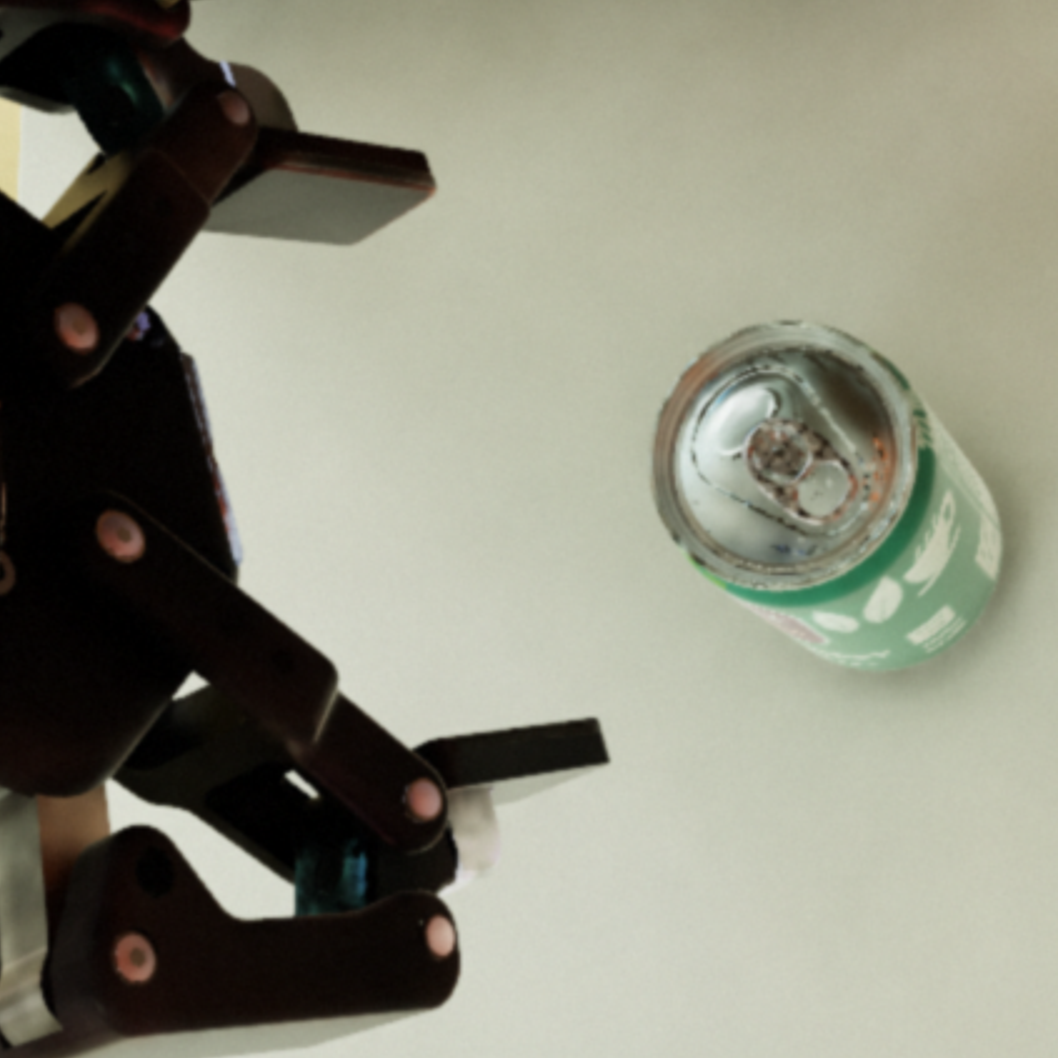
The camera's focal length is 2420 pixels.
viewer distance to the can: 18.4 inches
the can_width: 2.1 inches
